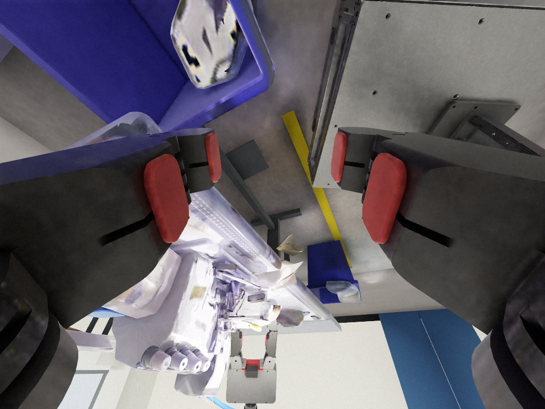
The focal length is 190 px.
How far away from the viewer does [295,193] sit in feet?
4.551

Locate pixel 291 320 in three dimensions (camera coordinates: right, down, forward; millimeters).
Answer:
(90, 551, 898)

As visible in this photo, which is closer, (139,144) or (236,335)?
(139,144)

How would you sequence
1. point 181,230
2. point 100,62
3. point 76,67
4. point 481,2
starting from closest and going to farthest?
point 181,230, point 76,67, point 100,62, point 481,2

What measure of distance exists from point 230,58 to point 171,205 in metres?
0.571

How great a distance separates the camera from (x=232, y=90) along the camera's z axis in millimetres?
481

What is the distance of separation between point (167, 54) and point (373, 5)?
0.767 meters

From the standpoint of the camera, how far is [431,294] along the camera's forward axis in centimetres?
6.0

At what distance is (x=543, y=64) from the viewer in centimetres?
44.9

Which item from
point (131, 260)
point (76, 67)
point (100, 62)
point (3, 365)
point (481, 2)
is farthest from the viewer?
point (481, 2)

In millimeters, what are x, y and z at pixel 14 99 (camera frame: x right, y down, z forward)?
(-1246, -505, 912)

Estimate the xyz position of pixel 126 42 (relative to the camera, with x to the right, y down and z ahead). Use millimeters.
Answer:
(-471, -523, 609)

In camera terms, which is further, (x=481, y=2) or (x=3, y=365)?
(x=481, y=2)

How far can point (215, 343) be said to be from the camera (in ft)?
1.425

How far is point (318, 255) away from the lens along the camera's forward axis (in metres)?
1.854

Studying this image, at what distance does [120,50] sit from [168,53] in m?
0.235

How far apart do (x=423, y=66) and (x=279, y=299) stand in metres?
0.873

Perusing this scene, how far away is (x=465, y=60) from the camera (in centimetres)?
44.4

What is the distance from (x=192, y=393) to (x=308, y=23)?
1.174 m

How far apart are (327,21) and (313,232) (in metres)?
1.448

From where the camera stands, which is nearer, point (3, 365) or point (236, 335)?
point (3, 365)

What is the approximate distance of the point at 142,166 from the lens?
6.3 cm

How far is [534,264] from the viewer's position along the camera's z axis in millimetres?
40
